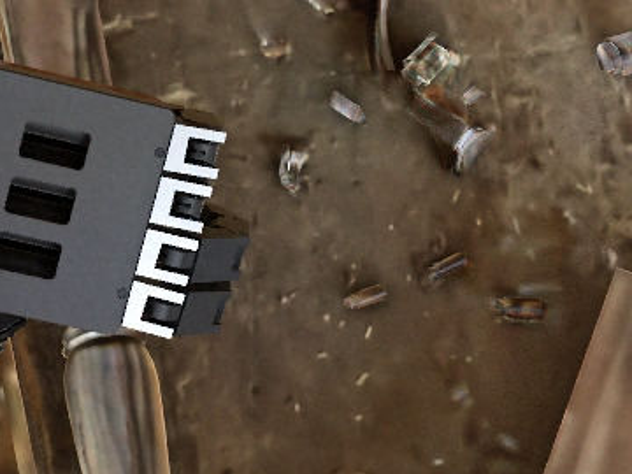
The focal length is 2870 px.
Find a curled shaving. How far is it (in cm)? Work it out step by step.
Position in the image: (522, 309)
Edges: (495, 307), (540, 307)
Size in the image = 540 − 495 = 45 px
Physical size ≈ 2.7 cm
Distance = focal length × physical size ÷ size in the image = 2870 × 2.7 ÷ 45 = 172.2 cm
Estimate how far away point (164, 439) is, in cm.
164.4
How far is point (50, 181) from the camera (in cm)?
149.1
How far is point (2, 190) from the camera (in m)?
1.487
